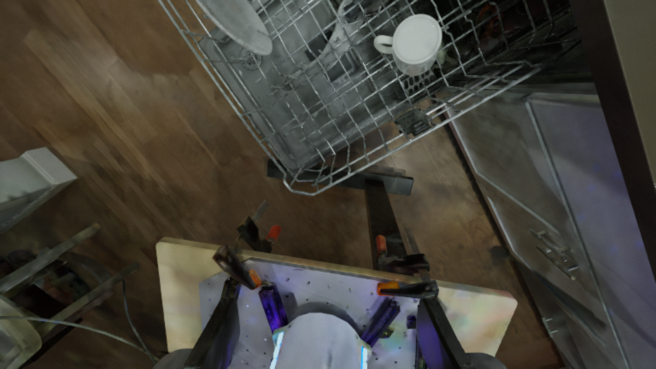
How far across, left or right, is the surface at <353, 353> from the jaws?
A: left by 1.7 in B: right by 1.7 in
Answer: B
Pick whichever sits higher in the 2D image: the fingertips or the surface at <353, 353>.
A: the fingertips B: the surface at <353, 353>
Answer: A
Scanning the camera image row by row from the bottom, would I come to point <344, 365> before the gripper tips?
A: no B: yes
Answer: B
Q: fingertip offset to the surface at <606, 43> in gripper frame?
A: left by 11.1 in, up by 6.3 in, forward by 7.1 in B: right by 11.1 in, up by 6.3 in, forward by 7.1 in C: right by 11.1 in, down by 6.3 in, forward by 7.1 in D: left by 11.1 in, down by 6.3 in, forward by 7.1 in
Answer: B
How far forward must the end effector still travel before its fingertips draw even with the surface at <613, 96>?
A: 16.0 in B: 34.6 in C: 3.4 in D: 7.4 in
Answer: D
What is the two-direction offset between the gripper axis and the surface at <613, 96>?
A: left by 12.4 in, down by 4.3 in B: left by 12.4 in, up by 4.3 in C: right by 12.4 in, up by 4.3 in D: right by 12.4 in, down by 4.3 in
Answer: C
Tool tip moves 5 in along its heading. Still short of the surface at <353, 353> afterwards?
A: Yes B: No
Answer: A
